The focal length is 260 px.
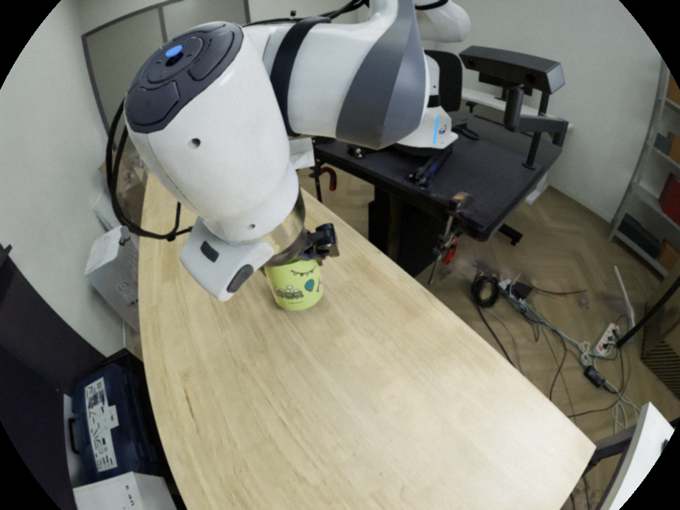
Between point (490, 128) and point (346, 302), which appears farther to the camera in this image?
point (490, 128)

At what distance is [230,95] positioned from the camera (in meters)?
0.087

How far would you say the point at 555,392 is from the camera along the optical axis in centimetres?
77.1

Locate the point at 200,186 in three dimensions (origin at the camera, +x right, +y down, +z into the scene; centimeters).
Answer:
(-7.1, -3.5, 11.6)

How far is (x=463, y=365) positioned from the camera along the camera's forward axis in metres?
0.335

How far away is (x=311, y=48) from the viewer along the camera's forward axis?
12.9 cm

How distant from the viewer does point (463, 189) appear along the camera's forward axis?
55.0 centimetres

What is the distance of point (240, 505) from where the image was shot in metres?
0.202

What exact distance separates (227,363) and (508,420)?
429 millimetres

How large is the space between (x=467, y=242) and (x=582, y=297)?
34.23 inches

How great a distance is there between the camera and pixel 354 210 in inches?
72.50

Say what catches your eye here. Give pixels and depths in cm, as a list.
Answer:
- white power strip (595, 350): 81.8 cm
- tool case (101, 416): 40.9 cm

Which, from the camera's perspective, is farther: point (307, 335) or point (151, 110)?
point (307, 335)

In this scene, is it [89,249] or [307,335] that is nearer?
[307,335]

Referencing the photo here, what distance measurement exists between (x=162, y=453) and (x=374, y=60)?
0.993 meters

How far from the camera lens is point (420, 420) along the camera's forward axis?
0.934 ft

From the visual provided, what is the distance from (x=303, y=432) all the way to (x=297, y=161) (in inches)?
13.08

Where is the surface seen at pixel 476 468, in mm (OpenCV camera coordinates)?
(175, 274, 221)
